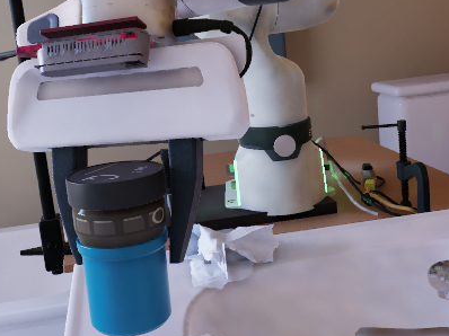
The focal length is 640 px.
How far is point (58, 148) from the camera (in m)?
0.530
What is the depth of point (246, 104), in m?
0.508
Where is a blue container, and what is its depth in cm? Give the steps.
Pixel: (139, 261)
Edges: (118, 208), (134, 335)
Size in the image = sqrt((134 - 118)^2 + (335 - 208)^2) = 128 px
Physical size ≈ 10.0 cm
Distance = focal length * physical size / size in the image = 640 * 10.0 / 128 = 50.0 cm
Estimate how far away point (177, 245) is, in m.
0.494
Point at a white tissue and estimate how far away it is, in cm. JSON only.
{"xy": [211, 250], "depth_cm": 70.6}
